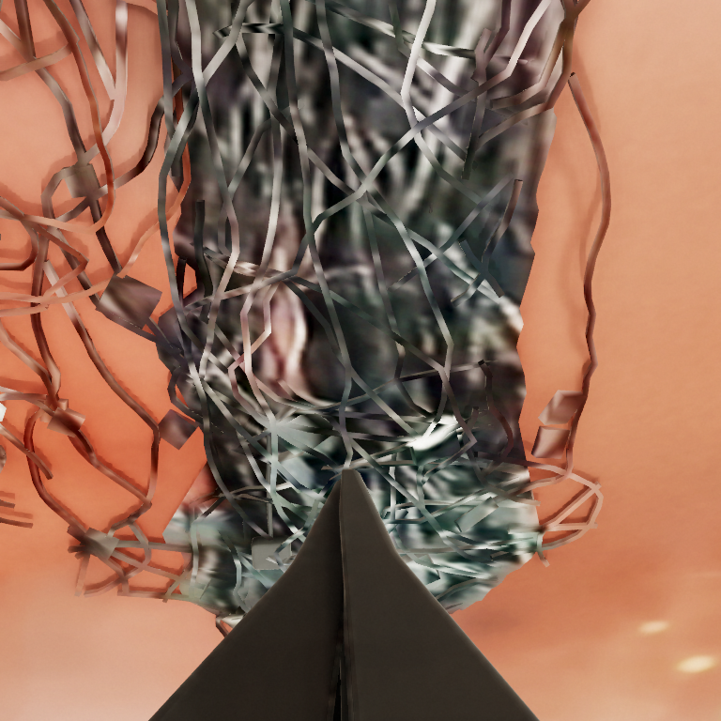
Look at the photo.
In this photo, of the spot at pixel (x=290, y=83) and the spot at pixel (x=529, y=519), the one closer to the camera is the spot at pixel (x=290, y=83).
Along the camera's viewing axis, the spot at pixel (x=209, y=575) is 17 centimetres out.
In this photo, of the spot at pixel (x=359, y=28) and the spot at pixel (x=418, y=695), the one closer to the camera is the spot at pixel (x=418, y=695).
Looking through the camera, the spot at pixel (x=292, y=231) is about 11 centimetres away.
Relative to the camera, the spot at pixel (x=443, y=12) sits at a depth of 9 centimetres.
